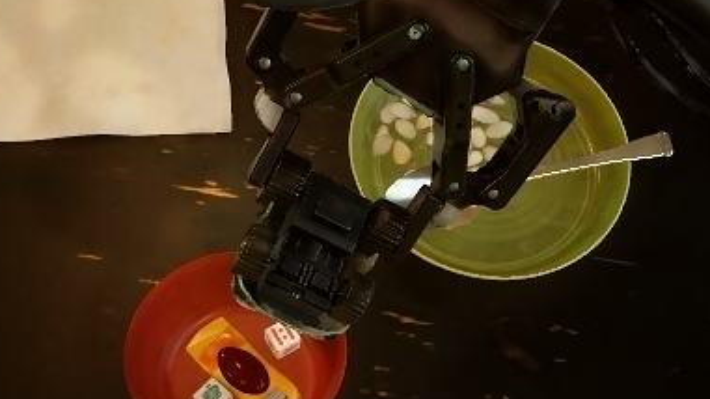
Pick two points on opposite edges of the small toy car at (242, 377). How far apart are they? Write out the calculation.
Actual size ≈ 2.7 cm
Endpoints: (230, 391), (262, 357)
Size in pixels = √((262 − 230)² + (391 − 357)²) = 47 px
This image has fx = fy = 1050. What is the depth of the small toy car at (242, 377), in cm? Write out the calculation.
Distance from the camera = focal length × actual size ÷ size in pixels = 1050 × 2.7 ÷ 47 = 60.3 cm
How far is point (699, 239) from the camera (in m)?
0.699
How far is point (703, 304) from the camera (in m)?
0.680
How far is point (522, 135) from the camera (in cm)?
49.6
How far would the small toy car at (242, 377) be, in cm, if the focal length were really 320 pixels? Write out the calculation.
Distance from the camera = focal length × actual size ÷ size in pixels = 320 × 2.7 ÷ 47 = 18.4 cm
